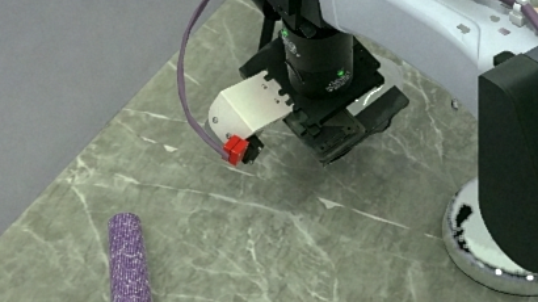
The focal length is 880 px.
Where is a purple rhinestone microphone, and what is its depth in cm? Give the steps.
Pixel: (129, 263)
Endpoints: (110, 301), (152, 299)
Apparent size = sqrt((152 - 110)^2 + (301 - 299)^2) = 42 px
Physical size ≈ 3.7 cm
Distance from the camera = focal length * physical size / apparent size = 880 * 3.7 / 42 = 77.5 cm
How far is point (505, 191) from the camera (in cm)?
49.6
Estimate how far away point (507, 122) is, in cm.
46.4
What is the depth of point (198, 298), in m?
0.820
